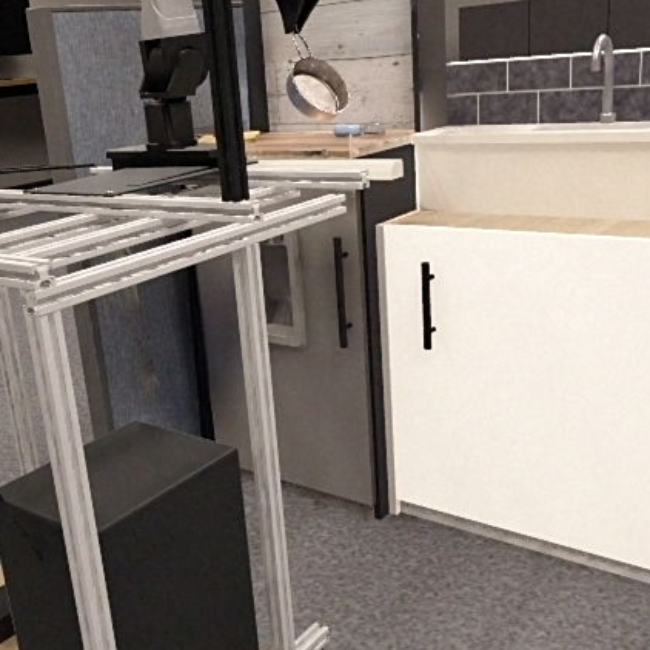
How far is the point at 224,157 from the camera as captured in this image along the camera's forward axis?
83.9 cm

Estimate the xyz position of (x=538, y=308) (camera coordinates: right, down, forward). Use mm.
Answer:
(285, -21, 1193)

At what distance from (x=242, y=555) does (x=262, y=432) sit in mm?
144

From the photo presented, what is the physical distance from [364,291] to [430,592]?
0.44 metres

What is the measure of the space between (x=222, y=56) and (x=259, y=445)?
392 mm

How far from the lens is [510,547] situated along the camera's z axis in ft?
4.37

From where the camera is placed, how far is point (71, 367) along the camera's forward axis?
7.379 ft

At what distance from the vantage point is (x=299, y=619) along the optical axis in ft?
3.89

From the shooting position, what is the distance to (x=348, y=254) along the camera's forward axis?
1.30 metres

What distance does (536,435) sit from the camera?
1.25 meters

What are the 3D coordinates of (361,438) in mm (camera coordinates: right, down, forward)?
(57, 179, 1383)

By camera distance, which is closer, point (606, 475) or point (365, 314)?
point (606, 475)

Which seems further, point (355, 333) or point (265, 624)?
point (355, 333)

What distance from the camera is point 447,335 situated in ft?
4.22

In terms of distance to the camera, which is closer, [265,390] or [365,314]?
[265,390]

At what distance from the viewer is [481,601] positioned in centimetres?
120.7

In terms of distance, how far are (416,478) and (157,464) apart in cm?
61.4
